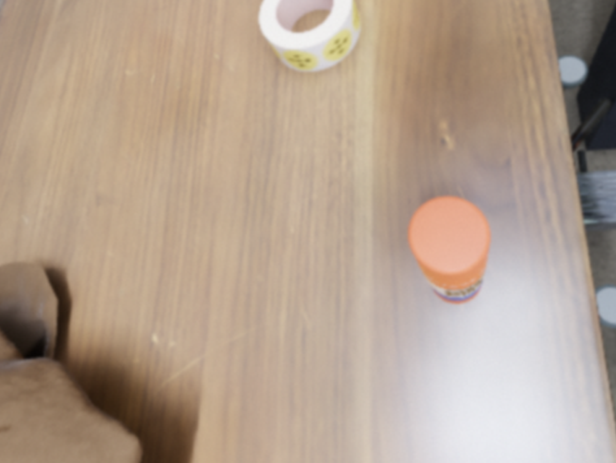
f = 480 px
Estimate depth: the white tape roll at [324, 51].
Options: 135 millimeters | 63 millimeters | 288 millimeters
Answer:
288 millimeters
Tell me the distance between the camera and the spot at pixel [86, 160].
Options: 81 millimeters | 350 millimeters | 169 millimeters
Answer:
350 millimeters
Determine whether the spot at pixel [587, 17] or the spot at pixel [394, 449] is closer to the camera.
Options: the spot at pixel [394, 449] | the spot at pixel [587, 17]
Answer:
the spot at pixel [394, 449]
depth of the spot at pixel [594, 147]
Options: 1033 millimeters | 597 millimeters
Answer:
1033 millimeters
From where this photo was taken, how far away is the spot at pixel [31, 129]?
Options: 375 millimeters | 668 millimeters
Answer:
375 millimeters
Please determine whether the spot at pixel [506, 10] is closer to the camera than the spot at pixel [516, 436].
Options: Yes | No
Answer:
No
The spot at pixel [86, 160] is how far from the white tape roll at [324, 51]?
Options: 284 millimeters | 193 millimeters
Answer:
193 millimeters
